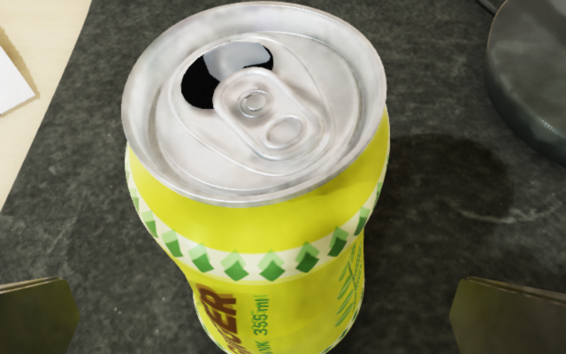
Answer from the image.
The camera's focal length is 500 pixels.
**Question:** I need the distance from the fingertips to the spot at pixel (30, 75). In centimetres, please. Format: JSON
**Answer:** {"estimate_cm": 23.5}

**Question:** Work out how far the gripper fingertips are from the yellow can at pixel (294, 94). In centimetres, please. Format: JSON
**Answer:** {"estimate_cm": 4.1}

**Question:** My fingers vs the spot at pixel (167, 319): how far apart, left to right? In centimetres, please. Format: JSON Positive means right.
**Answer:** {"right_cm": -4.2}

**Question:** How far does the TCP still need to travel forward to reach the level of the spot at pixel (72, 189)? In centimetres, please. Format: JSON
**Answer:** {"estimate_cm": 11.7}

